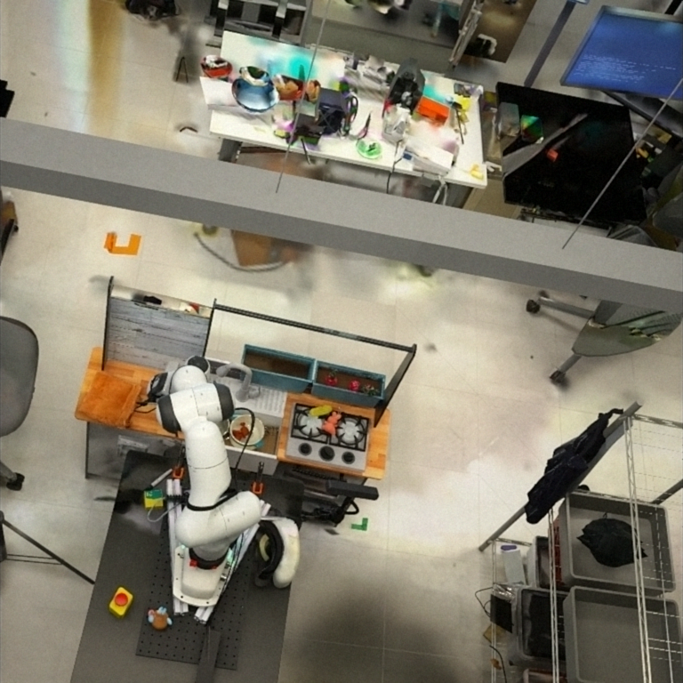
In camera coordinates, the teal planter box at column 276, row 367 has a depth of 363 cm.
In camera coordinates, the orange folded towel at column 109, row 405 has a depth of 353 cm.
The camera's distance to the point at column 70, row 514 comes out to 391 cm.
